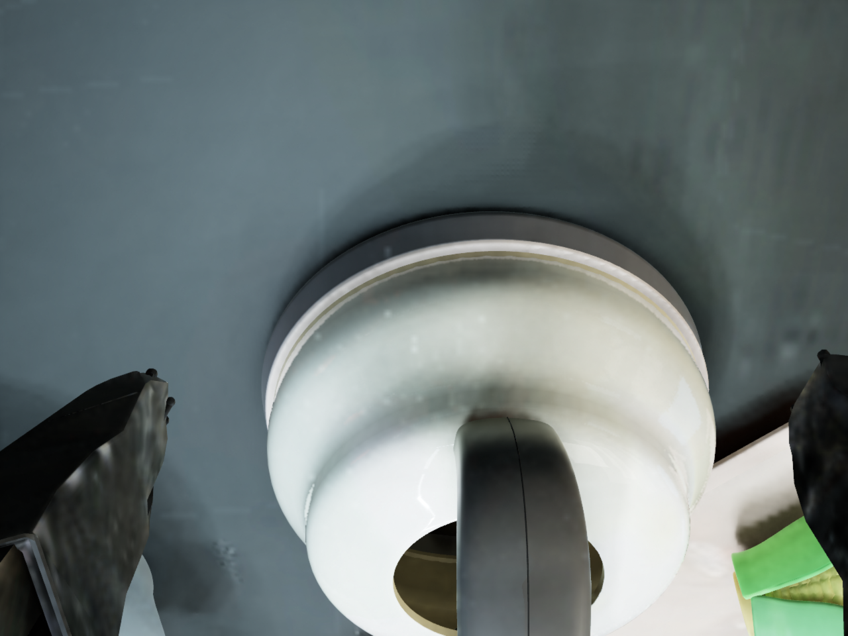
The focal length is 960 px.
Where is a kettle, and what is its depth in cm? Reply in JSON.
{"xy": [551, 428], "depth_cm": 20.5}
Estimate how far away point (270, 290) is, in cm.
26.1
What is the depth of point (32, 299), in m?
0.262
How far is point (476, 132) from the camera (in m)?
0.232
